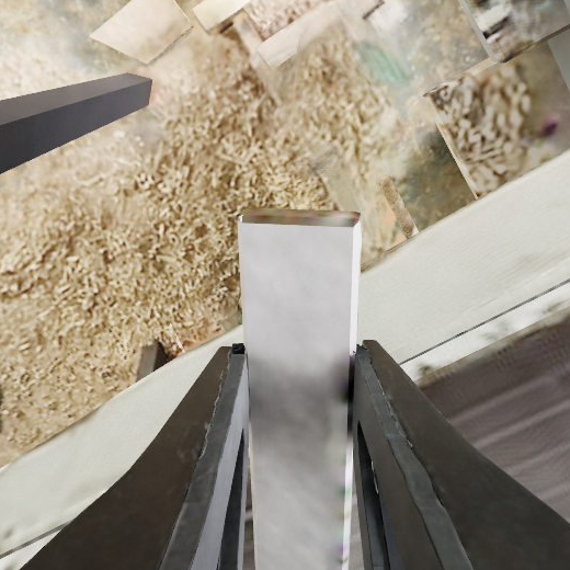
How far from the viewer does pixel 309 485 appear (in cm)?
10.7

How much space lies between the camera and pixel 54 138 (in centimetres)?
61.6

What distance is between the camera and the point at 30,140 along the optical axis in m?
0.557

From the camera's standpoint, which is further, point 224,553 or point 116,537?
point 224,553

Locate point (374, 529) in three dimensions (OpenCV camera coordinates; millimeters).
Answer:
(14, 36, 85)

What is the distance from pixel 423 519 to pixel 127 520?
28 millimetres

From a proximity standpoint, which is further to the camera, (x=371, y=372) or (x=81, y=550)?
(x=371, y=372)

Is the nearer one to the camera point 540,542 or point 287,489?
point 540,542

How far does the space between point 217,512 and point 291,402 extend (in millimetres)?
38

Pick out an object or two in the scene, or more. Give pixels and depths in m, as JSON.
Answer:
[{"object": "long grey metal bar", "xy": [310, 286], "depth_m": 0.084}]

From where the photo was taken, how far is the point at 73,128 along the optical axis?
665 mm

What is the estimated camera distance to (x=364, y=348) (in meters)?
0.090

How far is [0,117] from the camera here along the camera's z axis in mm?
508

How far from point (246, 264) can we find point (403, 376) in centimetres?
3.1

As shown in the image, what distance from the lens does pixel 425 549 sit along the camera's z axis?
0.051m

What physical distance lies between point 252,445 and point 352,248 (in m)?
0.048

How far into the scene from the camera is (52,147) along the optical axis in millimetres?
618

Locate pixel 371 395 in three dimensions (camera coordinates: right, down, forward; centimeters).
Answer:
(1.2, 1.5, 7.5)
